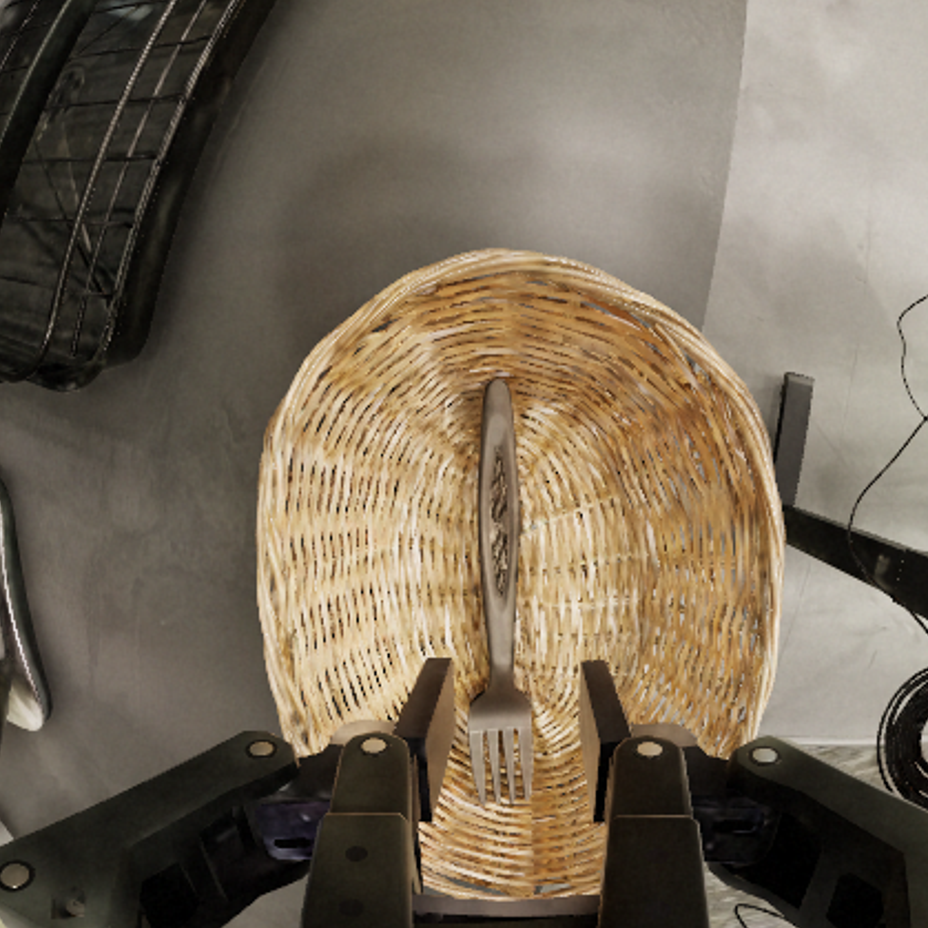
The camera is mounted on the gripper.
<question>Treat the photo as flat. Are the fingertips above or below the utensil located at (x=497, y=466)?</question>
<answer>Below.</answer>
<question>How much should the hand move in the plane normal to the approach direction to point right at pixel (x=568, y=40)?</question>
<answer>0.021 metres to the right / 0.234 metres up.</answer>
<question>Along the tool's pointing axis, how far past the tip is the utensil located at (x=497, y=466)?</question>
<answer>Roughly 0.061 metres.</answer>
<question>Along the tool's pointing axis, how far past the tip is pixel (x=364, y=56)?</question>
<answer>Roughly 0.079 metres.</answer>
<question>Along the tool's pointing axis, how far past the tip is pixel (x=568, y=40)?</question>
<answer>Roughly 0.079 metres.</answer>
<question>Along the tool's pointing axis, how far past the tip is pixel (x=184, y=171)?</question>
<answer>Roughly 0.057 metres.</answer>
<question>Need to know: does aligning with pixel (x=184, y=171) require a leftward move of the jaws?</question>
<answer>Yes.</answer>
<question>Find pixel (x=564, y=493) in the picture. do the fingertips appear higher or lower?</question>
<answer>Lower.</answer>
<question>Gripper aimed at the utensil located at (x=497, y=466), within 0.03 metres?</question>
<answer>No.</answer>
